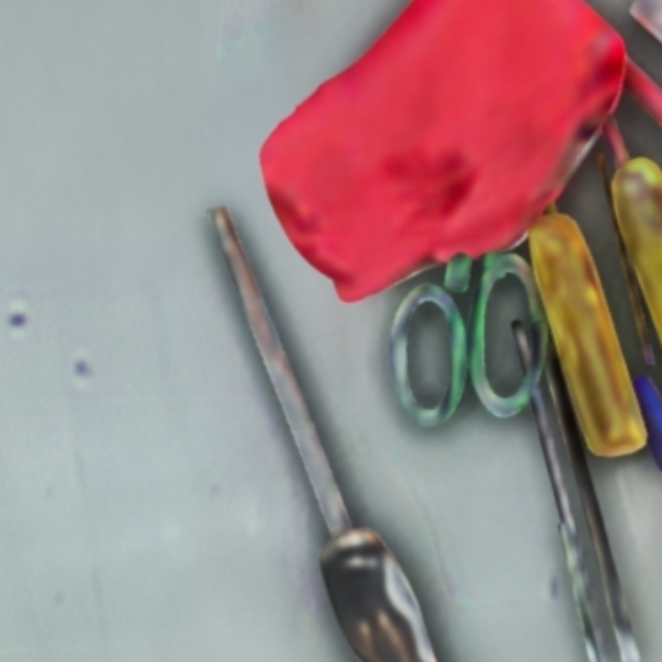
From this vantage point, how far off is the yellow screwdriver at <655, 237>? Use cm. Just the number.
61.0
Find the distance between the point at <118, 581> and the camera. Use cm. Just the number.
63.2
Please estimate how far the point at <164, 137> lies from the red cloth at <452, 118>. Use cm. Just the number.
10.3
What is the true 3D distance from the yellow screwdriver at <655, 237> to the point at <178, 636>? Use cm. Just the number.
19.9
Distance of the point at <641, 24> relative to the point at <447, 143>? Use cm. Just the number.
7.7
